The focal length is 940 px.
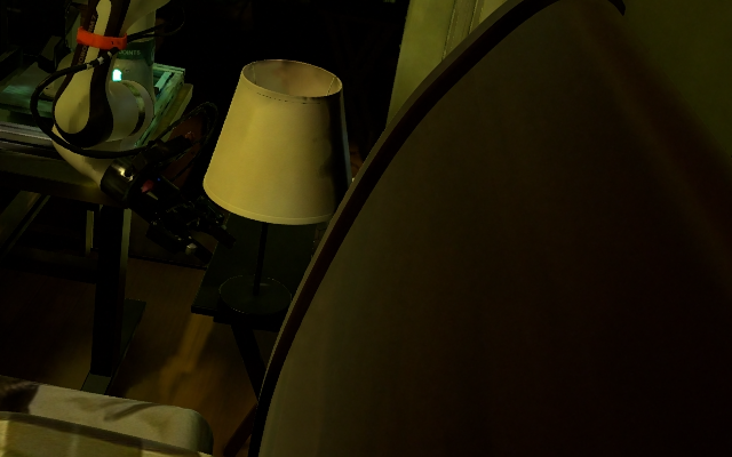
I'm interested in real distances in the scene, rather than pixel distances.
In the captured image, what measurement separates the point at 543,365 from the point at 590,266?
0.079 m

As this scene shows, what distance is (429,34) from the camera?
8.154 feet

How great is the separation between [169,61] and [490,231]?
1.947m

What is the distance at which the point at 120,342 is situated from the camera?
2.266 metres

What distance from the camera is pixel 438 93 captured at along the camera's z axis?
44.64 inches

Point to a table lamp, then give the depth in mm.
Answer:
[284,111], 1253 mm

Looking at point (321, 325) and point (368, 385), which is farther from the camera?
point (321, 325)

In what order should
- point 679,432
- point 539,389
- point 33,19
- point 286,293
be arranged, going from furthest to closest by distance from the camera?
point 33,19 → point 286,293 → point 539,389 → point 679,432

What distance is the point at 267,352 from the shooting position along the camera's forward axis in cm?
254.1

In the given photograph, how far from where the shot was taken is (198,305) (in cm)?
150.9

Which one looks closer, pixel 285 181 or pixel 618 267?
pixel 618 267

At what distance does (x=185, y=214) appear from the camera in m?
1.528

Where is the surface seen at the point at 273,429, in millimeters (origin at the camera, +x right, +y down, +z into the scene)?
(-115, 250, 1169)

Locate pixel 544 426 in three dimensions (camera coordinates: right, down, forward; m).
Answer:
(0.102, 0.113, 0.535)

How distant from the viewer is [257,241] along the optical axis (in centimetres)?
172.3

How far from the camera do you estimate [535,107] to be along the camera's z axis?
0.876 meters

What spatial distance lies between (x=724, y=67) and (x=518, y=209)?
0.205 metres

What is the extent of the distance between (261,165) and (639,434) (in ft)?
2.854
